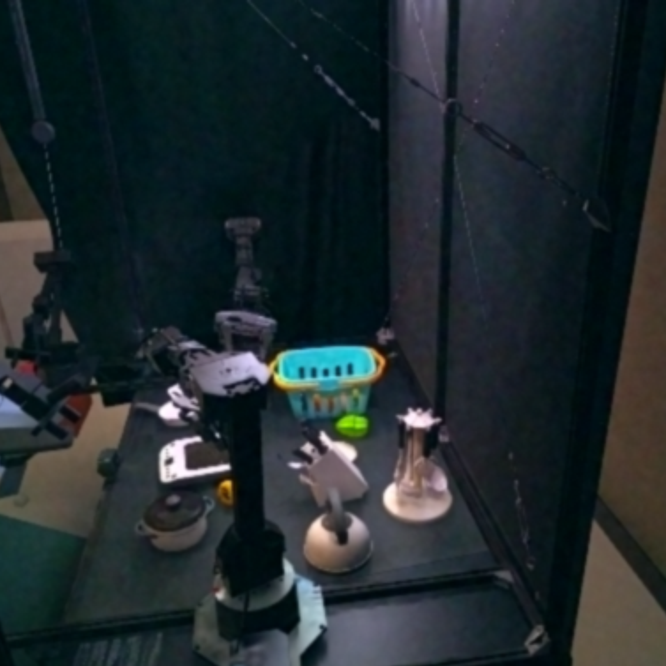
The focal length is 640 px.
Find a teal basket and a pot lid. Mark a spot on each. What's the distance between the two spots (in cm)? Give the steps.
Teal basket: pixel (368, 357), depth: about 164.6 cm
Pot lid: pixel (172, 514), depth: about 118.3 cm
Difference in the image plane: about 46.8 cm
Depth difference = 164.6 - 118.3 = 46.3 cm
Total distance = sqrt(difference in the image plane^2 + depth difference^2) = sqrt(46.8^2 + 46.3^2) = 65.8 cm
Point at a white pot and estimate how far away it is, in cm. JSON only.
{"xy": [177, 537], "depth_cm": 117.3}
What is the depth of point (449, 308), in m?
1.368
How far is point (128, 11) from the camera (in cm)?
156.3
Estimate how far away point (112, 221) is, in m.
1.780
